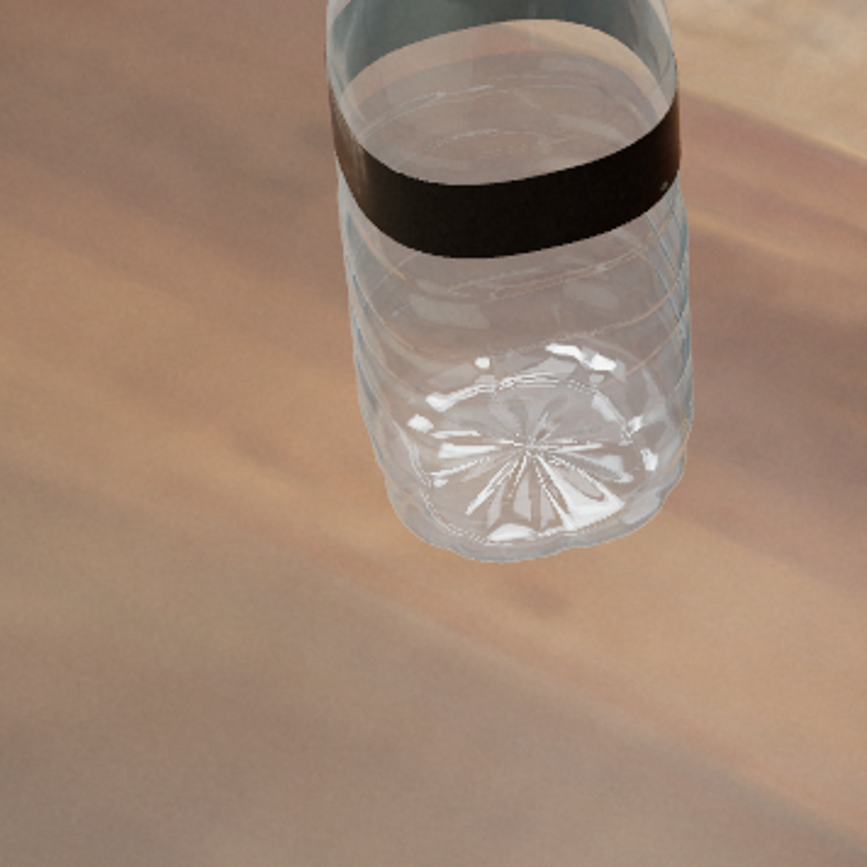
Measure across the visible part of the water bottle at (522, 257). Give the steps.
Actual size ≈ 5.9 cm
Opposite edges: (346, 270), (688, 245)
Size in the image = sqrt((688 - 346)^2 + (270 - 245)^2) = 343 px
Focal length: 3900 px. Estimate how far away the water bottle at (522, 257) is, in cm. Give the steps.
Distance = focal length * actual size / size in the image = 3900 * 5.9 / 343 = 67.1 cm
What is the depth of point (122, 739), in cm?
68.7
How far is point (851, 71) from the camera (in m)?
0.794
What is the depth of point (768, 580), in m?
0.704
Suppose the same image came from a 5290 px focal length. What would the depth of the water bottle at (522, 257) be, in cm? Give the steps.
Distance = focal length * actual size / size in the image = 5290 * 5.9 / 343 = 91.0 cm
